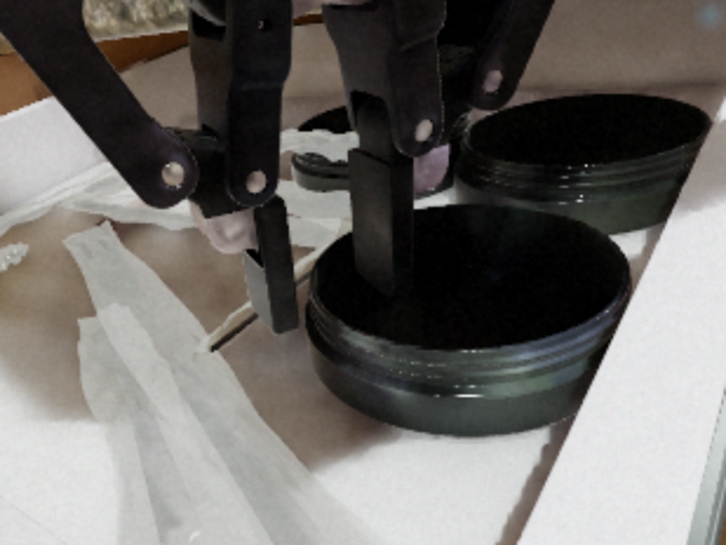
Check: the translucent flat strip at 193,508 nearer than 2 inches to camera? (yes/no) No
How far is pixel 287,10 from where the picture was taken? I'd estimate 4.6 inches.
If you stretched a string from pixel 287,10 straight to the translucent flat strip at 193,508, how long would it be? Around 4.4 inches.
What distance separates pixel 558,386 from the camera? 6.2 inches from the camera.
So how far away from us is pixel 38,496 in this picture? Estimated at 5.7 inches.
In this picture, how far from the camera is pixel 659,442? Roughly 3.6 inches.
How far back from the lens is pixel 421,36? The camera is 5.4 inches from pixel 421,36.
